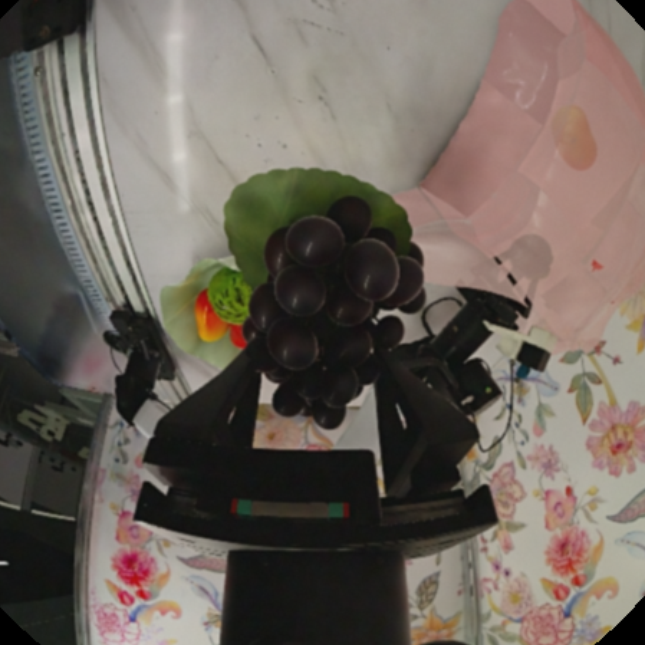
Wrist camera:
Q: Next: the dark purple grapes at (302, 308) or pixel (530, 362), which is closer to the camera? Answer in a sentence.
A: Comparing the dark purple grapes at (302, 308) with pixel (530, 362), the nearer to the camera is the dark purple grapes at (302, 308).
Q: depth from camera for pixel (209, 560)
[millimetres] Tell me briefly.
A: The distance between the lens and pixel (209, 560) is 513 mm.
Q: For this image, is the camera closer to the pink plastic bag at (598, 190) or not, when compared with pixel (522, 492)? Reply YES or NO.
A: YES
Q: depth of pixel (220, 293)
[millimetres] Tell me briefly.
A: The depth of pixel (220, 293) is 303 mm.
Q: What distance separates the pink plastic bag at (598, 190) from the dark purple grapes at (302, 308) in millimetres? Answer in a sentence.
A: Going straight from the pink plastic bag at (598, 190) to the dark purple grapes at (302, 308) covers 220 mm.
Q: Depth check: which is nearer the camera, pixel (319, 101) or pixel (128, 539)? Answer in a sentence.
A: Of pixel (319, 101) and pixel (128, 539), the shallower in depth is pixel (319, 101).
